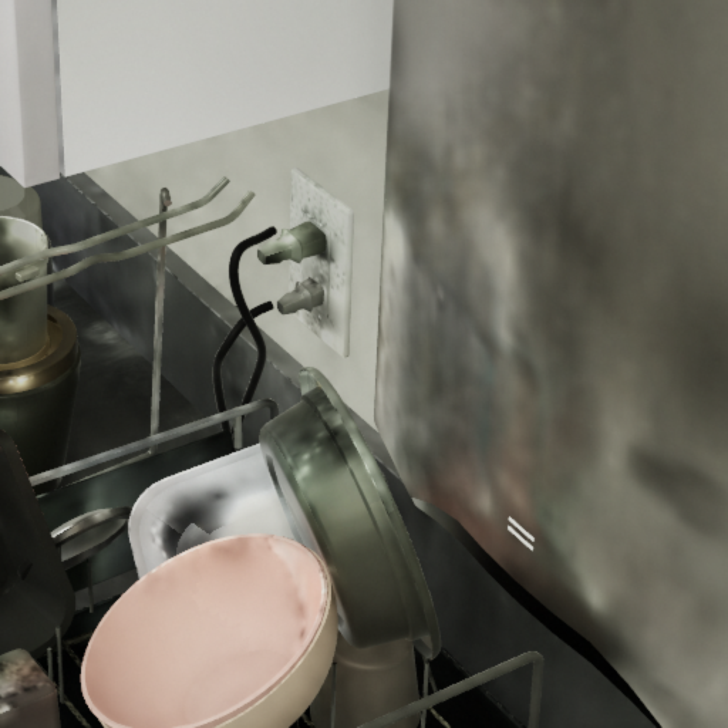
depth of the plug at (296, 299)
Answer:
About 1.48 m.
How far back from the lens is the pink bowl at (181, 657)?
Answer:
The camera is 1.25 m from the pink bowl at (181, 657).
Depth to the green bowl at (394, 597), please.
Answer:
Roughly 1.19 m.
The surface at (64, 656) — depth?
Answer:
The camera is 1.41 m from the surface at (64, 656).
The surface at (80, 27) and the surface at (61, 713): which of them is farther from the lens?
Answer:
The more distant is the surface at (61, 713).
the surface at (614, 622) further from lens than the surface at (131, 162)
True or false?
Answer:
false
What's the depth of the surface at (504, 467) in this frame?
Answer:
That's 0.95 m.
